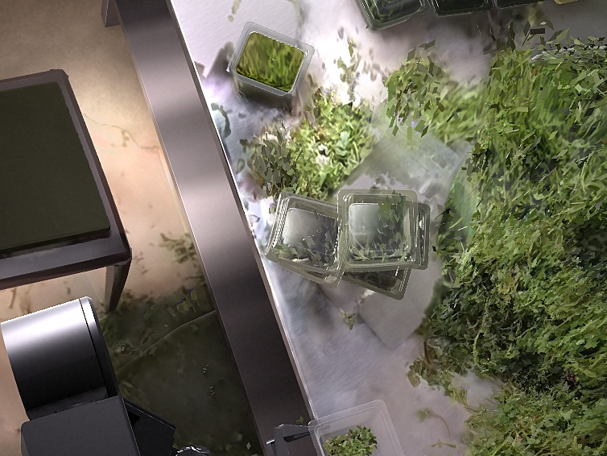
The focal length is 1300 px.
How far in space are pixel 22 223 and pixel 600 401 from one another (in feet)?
3.663

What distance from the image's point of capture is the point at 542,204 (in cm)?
215.0

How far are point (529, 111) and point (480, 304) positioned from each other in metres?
0.343

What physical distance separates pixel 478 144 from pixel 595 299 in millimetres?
344

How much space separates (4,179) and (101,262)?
244 mm

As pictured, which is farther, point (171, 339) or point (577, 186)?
point (171, 339)

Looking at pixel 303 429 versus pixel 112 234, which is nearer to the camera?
pixel 303 429

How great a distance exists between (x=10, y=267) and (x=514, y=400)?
3.231 ft

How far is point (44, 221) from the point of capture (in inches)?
97.19

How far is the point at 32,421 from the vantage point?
1.375m

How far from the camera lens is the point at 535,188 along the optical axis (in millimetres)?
2157

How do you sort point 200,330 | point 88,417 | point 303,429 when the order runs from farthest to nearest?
point 200,330
point 303,429
point 88,417

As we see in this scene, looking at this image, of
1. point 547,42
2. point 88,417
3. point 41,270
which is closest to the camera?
point 88,417

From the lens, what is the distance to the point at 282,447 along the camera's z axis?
6.558 feet

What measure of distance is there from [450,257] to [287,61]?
17.07 inches

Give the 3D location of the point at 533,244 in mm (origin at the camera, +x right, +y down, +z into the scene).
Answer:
(370, 27, 2091)

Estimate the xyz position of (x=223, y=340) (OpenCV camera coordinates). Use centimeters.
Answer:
(-17.2, 24.1, 278.9)

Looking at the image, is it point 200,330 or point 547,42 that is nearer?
point 547,42

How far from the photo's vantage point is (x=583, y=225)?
2074 mm

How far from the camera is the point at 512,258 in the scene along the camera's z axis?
6.869ft

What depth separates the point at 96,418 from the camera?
138.9 cm

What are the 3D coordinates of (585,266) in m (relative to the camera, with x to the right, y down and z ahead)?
(0.457, 0.062, 2.101)

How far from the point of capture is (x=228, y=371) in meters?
2.740
